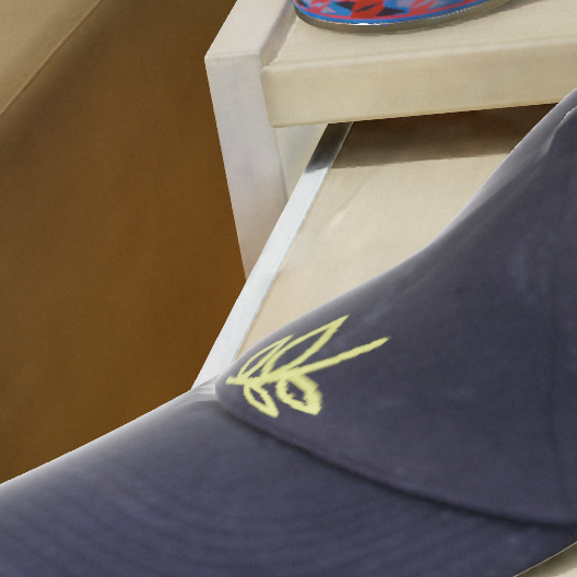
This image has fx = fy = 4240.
how far is it pixel [486, 19] to pixel [509, 517]
A) 60.9 centimeters B) 29.4 centimeters
Answer: B
Out of pixel [486, 19] and pixel [563, 459], which is closer in?
A) pixel [486, 19] B) pixel [563, 459]
Answer: B
300 centimeters: is pixel [167, 366] farther than that from the camera?
A) Yes B) No
Answer: B
Relative to the camera, is pixel [355, 1] nearer than pixel [546, 523]?
A) No B) Yes
Answer: A
From the viewpoint of this shot, is pixel [509, 517] under 78 centimeters away?
A) No B) Yes
Answer: A
In three-dimensional space, how far apart are pixel [267, 442] and pixel [167, 366]?
A) 24.2 centimeters B) 48.9 centimeters
Answer: B
What is the distance between the camera and pixel [267, 442]?
A) 155.1 centimeters B) 67.7 centimeters C) 234.8 centimeters D) 102.4 centimeters
Answer: D
